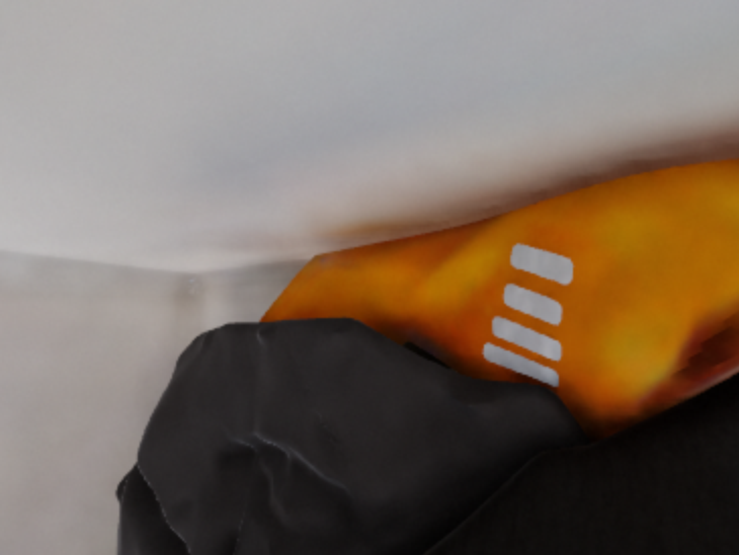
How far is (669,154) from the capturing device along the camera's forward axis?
69 millimetres

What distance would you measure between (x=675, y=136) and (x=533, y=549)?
2.92 inches

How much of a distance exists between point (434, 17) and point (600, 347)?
0.203 feet

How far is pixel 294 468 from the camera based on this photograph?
0.104 meters

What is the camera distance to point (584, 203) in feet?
0.242

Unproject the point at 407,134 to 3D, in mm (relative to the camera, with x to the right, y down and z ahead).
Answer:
(7, -26, 65)

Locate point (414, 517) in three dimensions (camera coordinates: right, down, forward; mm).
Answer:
(10, 51, 79)

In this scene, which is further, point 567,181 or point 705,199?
point 567,181

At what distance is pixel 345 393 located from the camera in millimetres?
91

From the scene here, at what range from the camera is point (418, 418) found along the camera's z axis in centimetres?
8.5

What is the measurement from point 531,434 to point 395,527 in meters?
0.035

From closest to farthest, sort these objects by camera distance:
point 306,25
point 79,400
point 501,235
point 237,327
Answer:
point 306,25
point 501,235
point 237,327
point 79,400

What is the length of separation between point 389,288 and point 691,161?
7.9 centimetres

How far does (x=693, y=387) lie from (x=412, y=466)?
5.6cm

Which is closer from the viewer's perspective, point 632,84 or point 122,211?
point 632,84

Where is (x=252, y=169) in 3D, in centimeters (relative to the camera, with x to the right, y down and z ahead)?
(-2.6, -2.4, 8.2)

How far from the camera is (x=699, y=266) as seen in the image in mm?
58

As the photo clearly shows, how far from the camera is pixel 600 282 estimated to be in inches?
2.64

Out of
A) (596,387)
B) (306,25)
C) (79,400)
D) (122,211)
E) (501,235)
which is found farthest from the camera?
(79,400)

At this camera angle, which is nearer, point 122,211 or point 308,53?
point 308,53

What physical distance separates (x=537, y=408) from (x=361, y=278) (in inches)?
2.73

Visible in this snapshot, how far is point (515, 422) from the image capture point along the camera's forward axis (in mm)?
77

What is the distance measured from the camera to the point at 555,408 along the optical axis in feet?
0.246
